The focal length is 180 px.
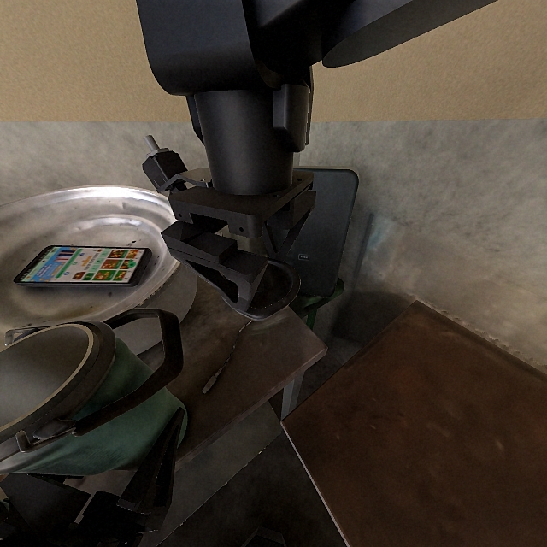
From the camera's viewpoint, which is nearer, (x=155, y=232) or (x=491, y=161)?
(x=155, y=232)

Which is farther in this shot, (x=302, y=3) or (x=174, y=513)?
(x=174, y=513)

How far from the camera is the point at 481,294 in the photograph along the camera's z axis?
49.7cm

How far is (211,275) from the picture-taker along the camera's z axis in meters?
0.139

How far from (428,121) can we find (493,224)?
30.6cm

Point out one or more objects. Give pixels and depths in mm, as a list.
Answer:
- black smartphone (63,270): 278 mm

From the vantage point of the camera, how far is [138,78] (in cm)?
47.0

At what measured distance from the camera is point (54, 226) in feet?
1.068

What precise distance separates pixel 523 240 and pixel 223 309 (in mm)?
700

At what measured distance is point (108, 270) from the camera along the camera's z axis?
0.286 metres

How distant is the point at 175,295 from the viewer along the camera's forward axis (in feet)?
1.019

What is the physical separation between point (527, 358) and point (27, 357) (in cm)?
92.8

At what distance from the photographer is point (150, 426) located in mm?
169

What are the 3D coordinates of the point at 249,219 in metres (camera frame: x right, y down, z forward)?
(-0.012, -0.027, 0.088)

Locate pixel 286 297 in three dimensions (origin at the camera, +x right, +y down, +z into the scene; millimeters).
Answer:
(13, 23, 174)

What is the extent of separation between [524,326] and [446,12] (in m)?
0.728

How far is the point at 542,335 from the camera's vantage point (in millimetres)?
433

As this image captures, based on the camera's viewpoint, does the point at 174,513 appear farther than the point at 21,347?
Yes
